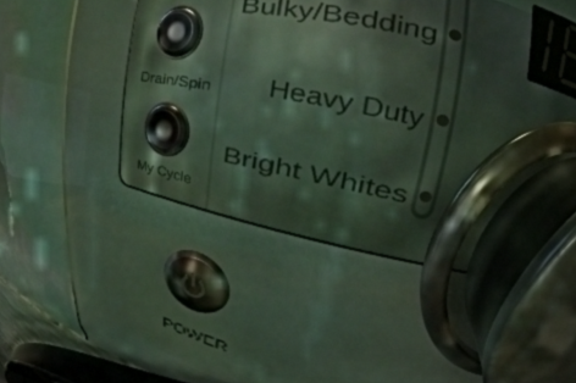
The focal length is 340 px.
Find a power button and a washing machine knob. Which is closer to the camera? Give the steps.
Power button: pixel (211, 295), depth ≈ 7.2 cm
Washing machine knob: pixel (549, 282), depth ≈ 2.9 cm
Compare the depths: 2.9 < 7.2
Answer: washing machine knob
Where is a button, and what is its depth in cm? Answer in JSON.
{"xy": [181, 22], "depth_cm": 6.1}
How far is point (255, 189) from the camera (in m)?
0.06
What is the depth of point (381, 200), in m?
0.06
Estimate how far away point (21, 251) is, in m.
0.10
